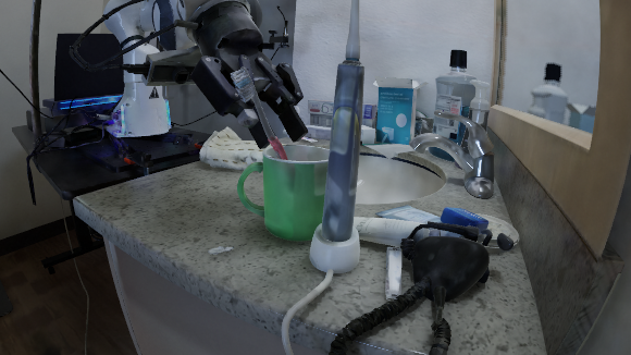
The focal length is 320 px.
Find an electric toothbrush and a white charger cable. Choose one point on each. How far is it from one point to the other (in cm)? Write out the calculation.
Electric toothbrush: at (354, 72), depth: about 24.0 cm
White charger cable: at (291, 311), depth: about 18.9 cm
Gap across the image: about 17.2 cm
Depth gap = 24.0 - 18.9 = 5.1 cm
Straight-line distance = sqrt(gap across the image^2 + depth gap^2) = sqrt(17.2^2 + 5.1^2) = 17.9 cm
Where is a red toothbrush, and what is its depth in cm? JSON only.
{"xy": [239, 83], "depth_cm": 24.5}
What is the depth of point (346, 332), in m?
0.178
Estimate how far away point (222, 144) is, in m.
0.569
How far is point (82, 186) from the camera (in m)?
0.507
